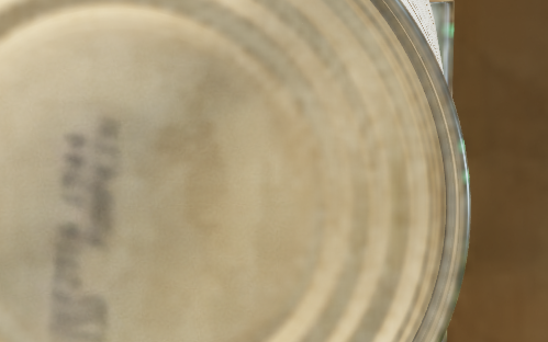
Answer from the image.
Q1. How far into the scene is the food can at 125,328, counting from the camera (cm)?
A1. 13.4 cm

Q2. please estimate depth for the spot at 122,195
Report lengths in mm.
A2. 130 mm

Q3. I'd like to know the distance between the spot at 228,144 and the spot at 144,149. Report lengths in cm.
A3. 0.9 cm

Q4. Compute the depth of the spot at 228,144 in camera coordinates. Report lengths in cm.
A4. 12.7 cm

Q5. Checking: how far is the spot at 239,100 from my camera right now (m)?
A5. 0.126 m

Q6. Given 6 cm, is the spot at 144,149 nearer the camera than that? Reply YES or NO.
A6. NO

